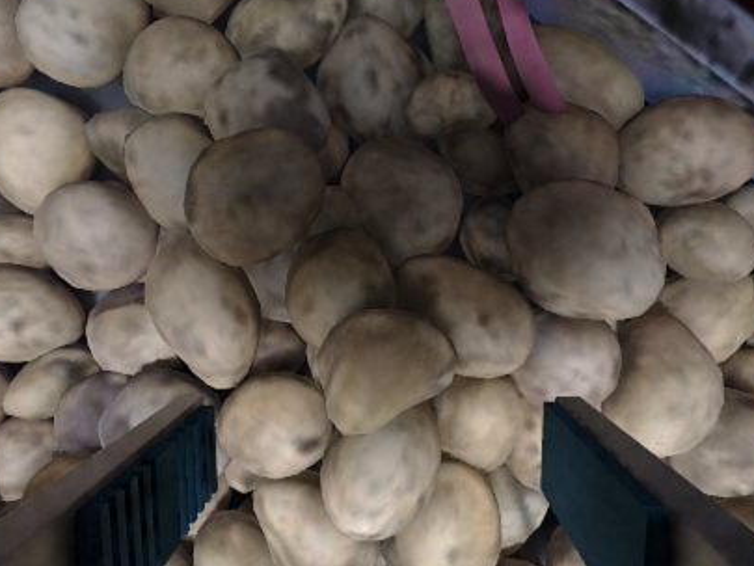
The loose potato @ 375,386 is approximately 4.3 centimeters in width.
